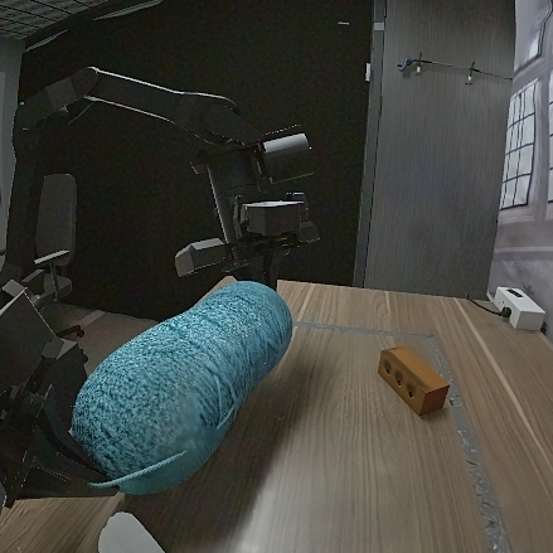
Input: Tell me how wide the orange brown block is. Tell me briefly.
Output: Approximately 55 mm.
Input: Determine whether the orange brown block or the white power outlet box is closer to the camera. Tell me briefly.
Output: The orange brown block is nearer.
